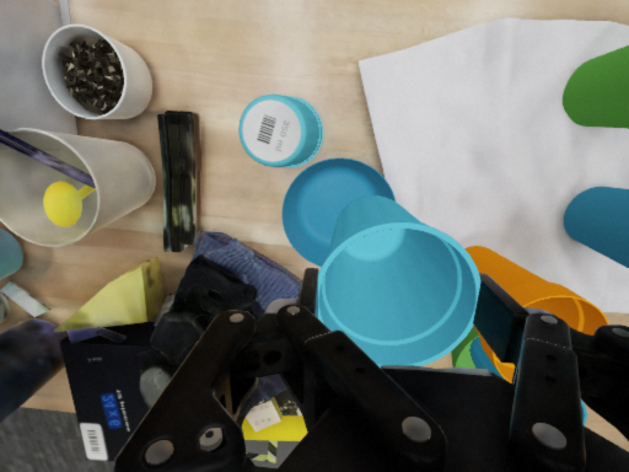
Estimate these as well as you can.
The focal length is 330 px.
**vertical gripper-frame offset to the cup located at 49,208 (inches)? Answer in JSON. Count down as positive.**
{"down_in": -0.5}

**vertical gripper-frame offset to the small white cup located at 90,58 (inches)? Answer in JSON. Positive means down.**
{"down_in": -5.4}

**vertical gripper-frame offset to the yellow wedge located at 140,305 (inches)? Answer in JSON. Use signs: + is down.**
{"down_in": 5.0}

**How far forward must the end effector still travel before its fingertips come level with the black stapler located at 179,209 (inches)? Answer in JSON.**
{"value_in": 8.0}

**Along the direction of approach, how far does the small white cup located at 90,58 lie ahead of the tips (inches)? Answer in JSON.**
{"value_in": 7.7}

